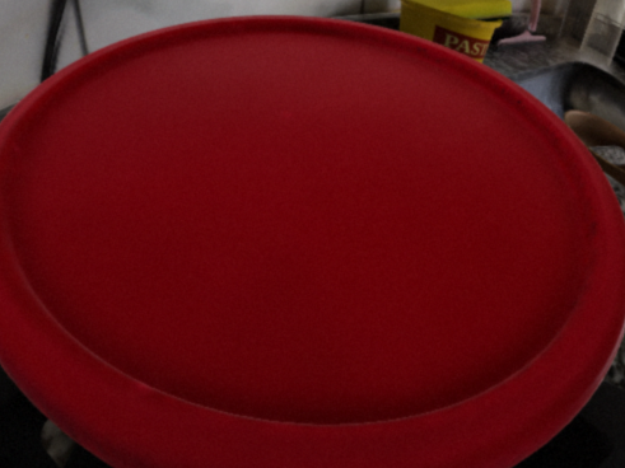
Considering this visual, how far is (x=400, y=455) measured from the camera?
0.080ft

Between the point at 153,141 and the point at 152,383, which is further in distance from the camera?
the point at 153,141

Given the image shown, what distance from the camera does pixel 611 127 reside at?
0.561 metres

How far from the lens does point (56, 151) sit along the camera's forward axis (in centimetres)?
5.1

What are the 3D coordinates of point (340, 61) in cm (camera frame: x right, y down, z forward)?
(0.6, -3.7, 8.0)

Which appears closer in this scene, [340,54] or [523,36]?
[340,54]

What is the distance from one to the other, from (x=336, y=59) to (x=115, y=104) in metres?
0.047

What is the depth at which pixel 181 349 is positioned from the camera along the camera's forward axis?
32 mm

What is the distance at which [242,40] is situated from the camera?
0.286 feet

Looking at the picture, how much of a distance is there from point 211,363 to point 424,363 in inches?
0.74

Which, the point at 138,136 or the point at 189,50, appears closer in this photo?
the point at 138,136

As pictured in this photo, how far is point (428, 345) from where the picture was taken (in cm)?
3.5

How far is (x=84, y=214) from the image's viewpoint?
0.042 meters

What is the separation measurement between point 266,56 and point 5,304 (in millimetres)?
70

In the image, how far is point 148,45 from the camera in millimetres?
78

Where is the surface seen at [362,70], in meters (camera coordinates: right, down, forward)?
(0.011, -0.034, 0.078)
